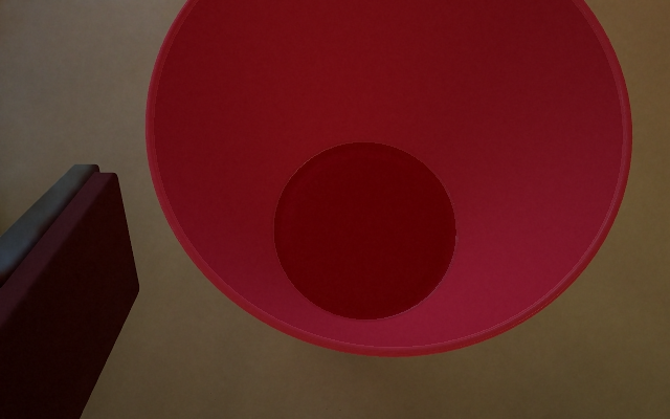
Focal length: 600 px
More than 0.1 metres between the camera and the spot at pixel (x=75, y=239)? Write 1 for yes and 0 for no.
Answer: 0
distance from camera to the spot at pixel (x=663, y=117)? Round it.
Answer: 0.18 metres
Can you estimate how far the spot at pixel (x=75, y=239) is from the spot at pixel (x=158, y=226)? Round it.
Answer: 0.10 metres
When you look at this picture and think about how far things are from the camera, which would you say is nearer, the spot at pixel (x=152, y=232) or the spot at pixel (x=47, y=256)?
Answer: the spot at pixel (x=47, y=256)
